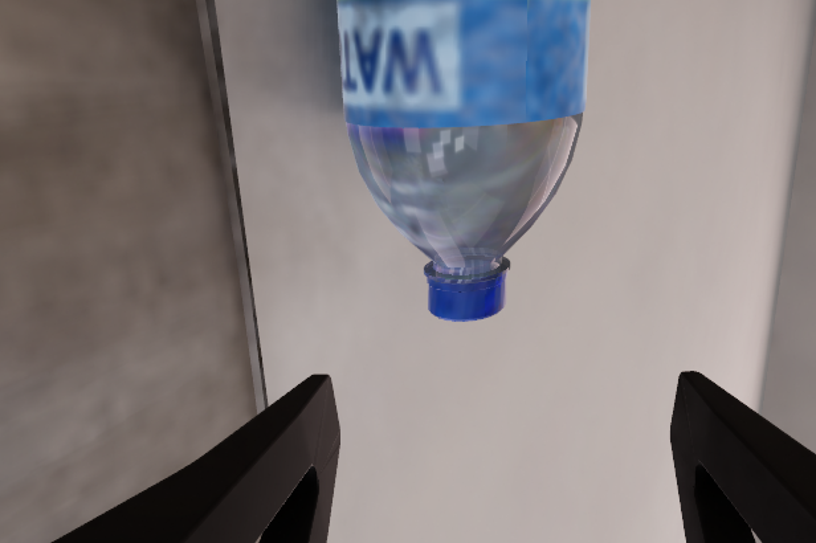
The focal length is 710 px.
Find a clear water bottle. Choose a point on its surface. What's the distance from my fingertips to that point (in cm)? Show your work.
Where the fingertips would meet: at (504, 402), depth: about 11.5 cm
Clear water bottle: at (417, 56), depth: about 21.6 cm
Ahead = object depth - fingertip depth = 21.6 - 11.5 = 10.1 cm
Right of the fingertips: about -2.5 cm
Down from the fingertips: about -9.1 cm
Distance = sqrt(ahead^2 + right^2 + down^2) = sqrt(10.1^2 + (-2.5)^2 + (-9.1)^2) = 13.8 cm
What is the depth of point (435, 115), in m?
0.221
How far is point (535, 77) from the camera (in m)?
0.226
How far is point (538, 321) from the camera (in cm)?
47.2
